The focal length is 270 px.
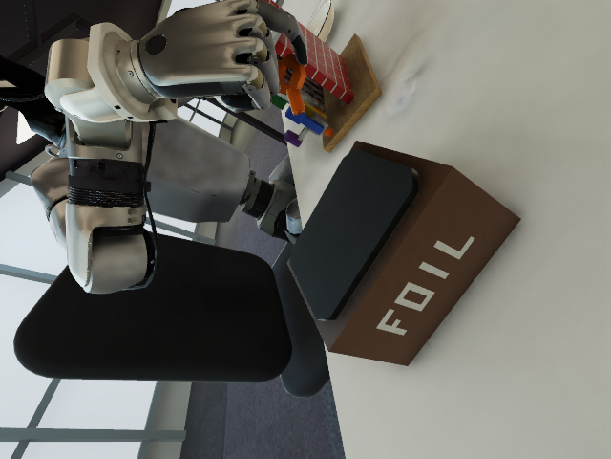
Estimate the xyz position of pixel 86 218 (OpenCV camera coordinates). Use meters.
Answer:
(-0.199, -0.010, 0.249)

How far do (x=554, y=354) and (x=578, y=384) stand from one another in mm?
14

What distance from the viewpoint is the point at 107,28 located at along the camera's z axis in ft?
0.67

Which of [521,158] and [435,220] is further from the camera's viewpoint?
[521,158]

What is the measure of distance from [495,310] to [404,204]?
9.1 cm

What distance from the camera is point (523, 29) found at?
0.732 ft

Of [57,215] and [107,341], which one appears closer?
[57,215]

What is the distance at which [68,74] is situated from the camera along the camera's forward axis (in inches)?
7.82

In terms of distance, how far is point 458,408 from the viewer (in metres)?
0.17

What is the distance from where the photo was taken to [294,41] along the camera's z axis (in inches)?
9.24

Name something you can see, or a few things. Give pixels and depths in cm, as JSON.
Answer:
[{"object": "box", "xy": [457, 239], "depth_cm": 16.4}, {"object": "wall", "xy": [339, 80], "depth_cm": 41.2}, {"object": "black rectangular plate", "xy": [346, 248], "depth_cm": 18.2}]

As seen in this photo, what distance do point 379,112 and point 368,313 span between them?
29.2cm

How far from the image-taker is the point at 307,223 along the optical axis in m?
0.24

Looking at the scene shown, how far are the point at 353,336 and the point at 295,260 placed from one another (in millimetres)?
86

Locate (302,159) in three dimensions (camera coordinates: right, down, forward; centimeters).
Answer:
(-0.7, -14.0, 54.6)

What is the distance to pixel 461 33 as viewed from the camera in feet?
0.93

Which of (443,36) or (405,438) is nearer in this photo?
(405,438)

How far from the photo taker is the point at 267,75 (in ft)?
0.70
